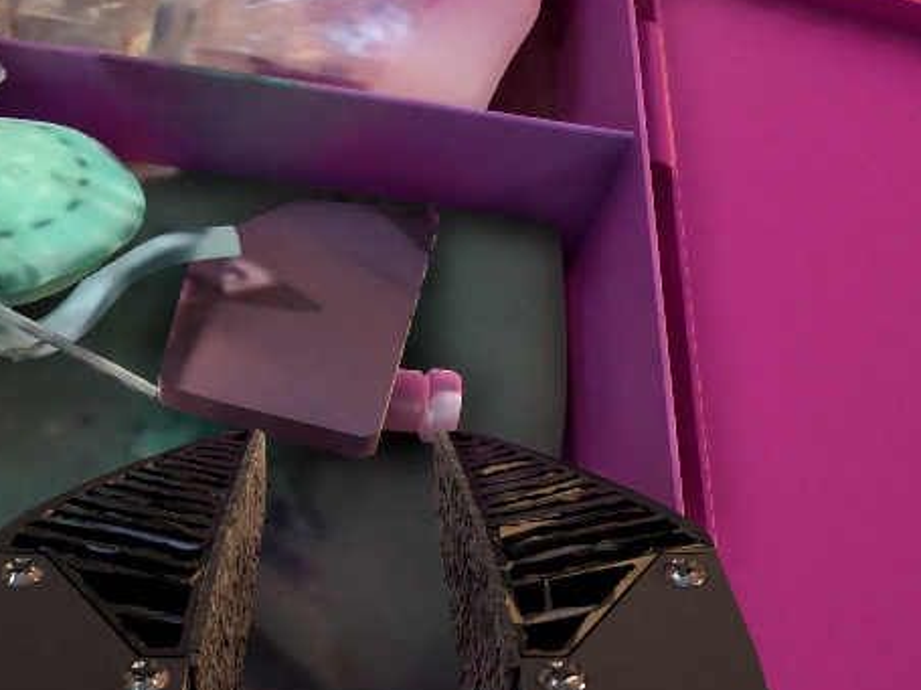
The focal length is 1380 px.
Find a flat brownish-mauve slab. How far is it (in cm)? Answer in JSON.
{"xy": [320, 359], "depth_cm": 22.5}
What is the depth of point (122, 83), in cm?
25.3
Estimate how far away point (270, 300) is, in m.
0.236
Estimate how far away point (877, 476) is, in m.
0.254
